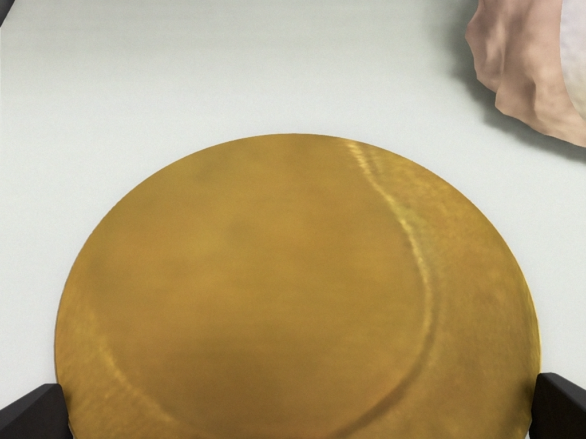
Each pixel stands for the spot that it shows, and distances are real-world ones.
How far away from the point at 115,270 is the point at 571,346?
108mm

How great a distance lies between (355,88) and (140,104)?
0.07 m

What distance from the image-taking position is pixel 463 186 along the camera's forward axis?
184mm

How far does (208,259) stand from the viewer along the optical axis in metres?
0.14

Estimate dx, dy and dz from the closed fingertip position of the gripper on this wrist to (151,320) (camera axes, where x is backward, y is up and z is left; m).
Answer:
(-0.013, 0.013, 0.030)

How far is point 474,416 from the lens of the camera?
114 mm

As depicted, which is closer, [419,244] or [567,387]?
[567,387]

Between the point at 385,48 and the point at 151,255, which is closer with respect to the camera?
the point at 151,255

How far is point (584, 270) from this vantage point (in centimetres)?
16.5

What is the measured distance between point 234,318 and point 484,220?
0.197 ft

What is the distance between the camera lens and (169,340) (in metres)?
0.12

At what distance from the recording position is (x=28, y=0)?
0.25m

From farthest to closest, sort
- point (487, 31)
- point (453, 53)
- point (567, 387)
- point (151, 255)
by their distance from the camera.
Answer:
point (453, 53) → point (487, 31) → point (151, 255) → point (567, 387)

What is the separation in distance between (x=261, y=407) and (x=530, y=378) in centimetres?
5.1

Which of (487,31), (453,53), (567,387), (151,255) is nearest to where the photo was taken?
(567,387)

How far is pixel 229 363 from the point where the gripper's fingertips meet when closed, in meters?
0.02

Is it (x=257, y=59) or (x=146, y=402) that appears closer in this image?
(x=146, y=402)

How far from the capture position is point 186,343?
0.406 feet

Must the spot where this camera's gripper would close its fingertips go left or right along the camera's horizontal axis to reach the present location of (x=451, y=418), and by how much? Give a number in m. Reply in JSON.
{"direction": "right", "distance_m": 0.028}

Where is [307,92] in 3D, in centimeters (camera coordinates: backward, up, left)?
(-21.2, 4.3, -0.5)

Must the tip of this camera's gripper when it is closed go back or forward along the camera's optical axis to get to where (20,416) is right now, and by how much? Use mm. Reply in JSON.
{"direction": "back", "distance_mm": 19}

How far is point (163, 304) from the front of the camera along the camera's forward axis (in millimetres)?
129

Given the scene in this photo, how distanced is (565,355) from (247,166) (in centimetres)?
8.9

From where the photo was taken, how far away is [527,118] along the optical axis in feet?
0.61

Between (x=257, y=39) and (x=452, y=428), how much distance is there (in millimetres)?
163

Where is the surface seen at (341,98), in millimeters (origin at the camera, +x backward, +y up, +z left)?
(-210, 40, -16)

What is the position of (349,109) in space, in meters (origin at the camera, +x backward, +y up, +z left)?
(-0.206, 0.036, -0.018)
